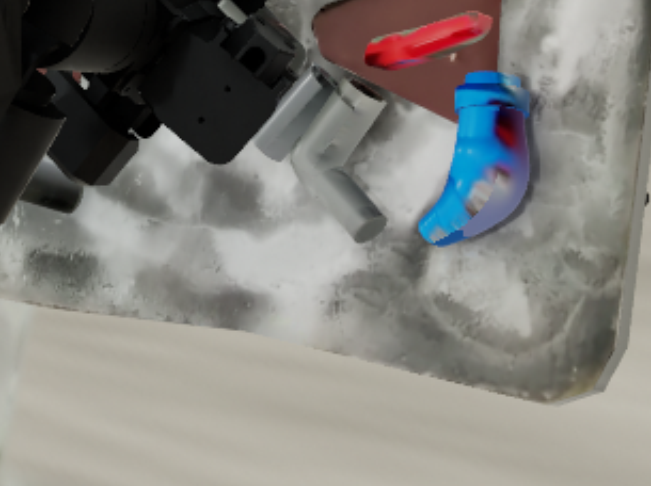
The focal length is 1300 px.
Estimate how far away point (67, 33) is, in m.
0.548
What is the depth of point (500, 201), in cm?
65.0
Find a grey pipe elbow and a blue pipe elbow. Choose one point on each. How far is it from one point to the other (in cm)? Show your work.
Grey pipe elbow: at (331, 146), depth ≈ 72.0 cm
Blue pipe elbow: at (455, 218), depth ≈ 65.8 cm
Difference across the image ≈ 6.7 cm
Depth difference = 72.0 − 65.8 = 6.2 cm
Distance = √(difference across the image² + depth difference²) = √(6.7² + 6.2²) = 9.1 cm
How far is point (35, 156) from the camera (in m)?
0.583
